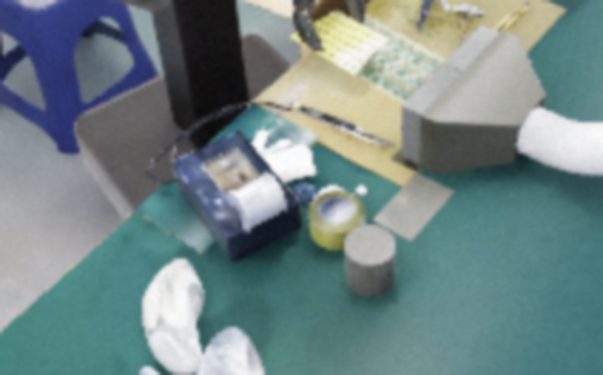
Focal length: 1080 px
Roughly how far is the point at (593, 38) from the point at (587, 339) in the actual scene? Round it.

Approximately 0.7 m.

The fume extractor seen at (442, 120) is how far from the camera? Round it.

Approximately 1.8 m.

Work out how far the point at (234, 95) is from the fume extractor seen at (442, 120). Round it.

Approximately 0.8 m.

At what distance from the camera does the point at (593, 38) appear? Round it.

Approximately 2.1 m.

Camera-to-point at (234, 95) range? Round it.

Approximately 2.5 m.

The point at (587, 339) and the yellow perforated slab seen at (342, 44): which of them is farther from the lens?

The yellow perforated slab seen at (342, 44).

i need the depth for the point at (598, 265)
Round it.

Approximately 1.7 m.

